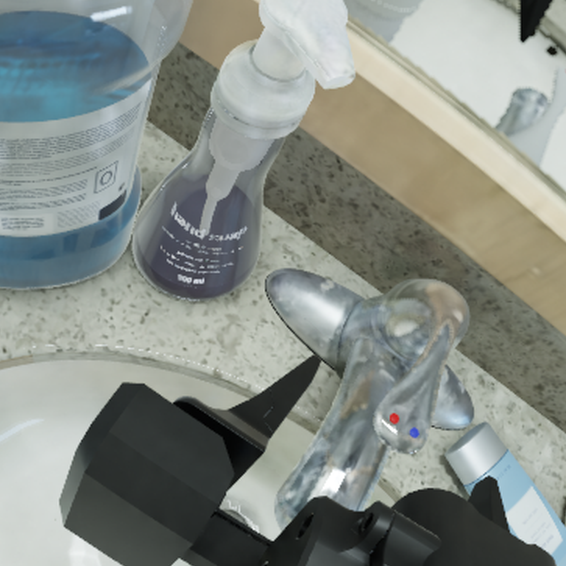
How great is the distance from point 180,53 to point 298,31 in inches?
6.24

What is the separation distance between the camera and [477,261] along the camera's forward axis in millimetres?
341

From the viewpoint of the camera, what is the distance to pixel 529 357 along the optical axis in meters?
0.375

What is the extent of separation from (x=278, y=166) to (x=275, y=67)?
138 mm

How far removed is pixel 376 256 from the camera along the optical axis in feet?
1.266

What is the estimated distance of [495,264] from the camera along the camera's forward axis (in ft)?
1.099

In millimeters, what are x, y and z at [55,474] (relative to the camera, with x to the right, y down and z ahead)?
(-166, 130, 410)

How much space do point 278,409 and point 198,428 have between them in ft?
0.147

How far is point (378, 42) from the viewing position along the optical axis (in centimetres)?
29.3

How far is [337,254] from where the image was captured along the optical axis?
405mm

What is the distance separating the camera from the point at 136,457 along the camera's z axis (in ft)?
0.490

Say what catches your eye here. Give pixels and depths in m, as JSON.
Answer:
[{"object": "tap", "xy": [420, 315], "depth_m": 0.292}, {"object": "pump bottle", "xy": [209, 231], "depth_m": 0.318}]

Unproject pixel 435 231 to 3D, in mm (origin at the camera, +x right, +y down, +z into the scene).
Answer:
(85, -30, 343)

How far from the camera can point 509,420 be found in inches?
15.77

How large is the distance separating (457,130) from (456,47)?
0.042 meters
